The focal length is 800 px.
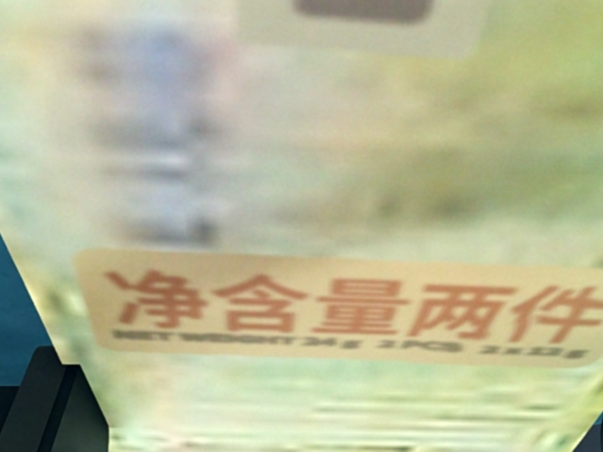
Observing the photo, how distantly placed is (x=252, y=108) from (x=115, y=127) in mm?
12

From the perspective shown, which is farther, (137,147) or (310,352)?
(310,352)

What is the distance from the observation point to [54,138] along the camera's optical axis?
0.070m

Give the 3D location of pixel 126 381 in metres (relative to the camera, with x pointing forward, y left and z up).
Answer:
(0.107, 0.023, -0.021)

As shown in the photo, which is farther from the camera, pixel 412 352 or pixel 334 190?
pixel 412 352

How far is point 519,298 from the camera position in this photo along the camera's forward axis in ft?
0.295

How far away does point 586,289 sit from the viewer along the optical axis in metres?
0.088

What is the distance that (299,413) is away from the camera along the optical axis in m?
0.115

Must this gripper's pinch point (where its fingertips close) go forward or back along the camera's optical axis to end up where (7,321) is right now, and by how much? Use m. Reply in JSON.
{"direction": "forward", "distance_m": 0.164}

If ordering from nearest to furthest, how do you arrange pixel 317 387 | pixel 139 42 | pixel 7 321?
pixel 139 42 → pixel 317 387 → pixel 7 321

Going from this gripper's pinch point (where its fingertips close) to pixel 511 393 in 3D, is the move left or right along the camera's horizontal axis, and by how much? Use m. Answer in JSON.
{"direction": "right", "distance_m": 0.021}

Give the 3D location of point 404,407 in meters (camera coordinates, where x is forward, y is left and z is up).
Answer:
(0.113, -0.015, -0.026)

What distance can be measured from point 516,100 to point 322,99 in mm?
16

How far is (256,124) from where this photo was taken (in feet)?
0.224

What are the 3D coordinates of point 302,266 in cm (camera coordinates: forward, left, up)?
(8.5, 0.0, -0.4)

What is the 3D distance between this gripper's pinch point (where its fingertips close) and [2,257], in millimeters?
167

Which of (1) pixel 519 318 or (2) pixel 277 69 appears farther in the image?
(1) pixel 519 318

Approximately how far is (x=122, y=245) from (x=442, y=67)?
38mm

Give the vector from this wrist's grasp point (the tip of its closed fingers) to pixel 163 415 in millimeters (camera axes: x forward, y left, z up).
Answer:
(0, 28, -4)

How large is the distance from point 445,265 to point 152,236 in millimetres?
31

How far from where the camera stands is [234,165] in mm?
72

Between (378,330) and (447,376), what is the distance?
0.015 metres

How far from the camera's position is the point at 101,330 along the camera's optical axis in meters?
0.096

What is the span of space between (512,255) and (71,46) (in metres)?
0.048

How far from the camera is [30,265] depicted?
0.280 feet

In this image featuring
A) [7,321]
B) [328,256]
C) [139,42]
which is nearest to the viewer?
[139,42]

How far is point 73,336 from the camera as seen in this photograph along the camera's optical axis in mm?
97
